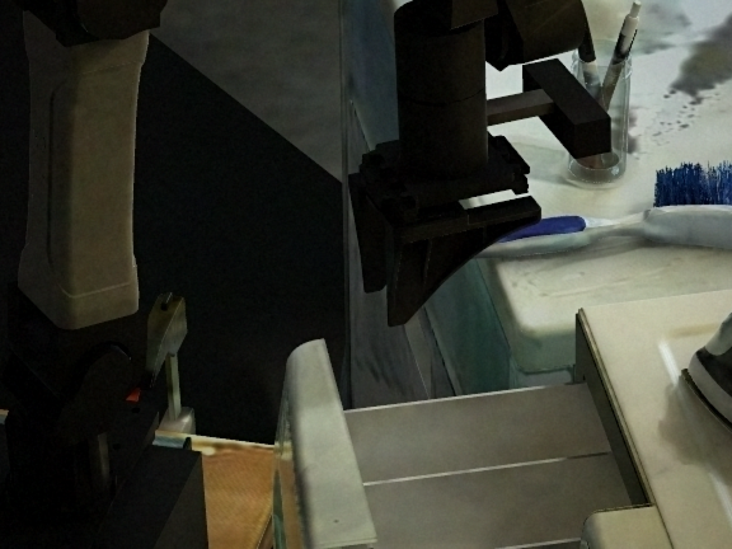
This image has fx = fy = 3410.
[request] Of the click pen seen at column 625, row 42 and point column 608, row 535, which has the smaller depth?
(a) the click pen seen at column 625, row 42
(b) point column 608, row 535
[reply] b
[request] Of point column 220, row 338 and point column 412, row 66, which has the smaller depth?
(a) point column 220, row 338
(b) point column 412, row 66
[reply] b
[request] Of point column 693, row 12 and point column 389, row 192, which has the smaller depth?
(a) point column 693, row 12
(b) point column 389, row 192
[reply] b
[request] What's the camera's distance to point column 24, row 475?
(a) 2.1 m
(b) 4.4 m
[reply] a
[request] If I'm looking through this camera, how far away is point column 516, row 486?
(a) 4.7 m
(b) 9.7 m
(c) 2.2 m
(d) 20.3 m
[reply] c
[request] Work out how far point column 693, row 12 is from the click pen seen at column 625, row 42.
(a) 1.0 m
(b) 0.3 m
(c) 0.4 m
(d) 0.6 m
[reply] b
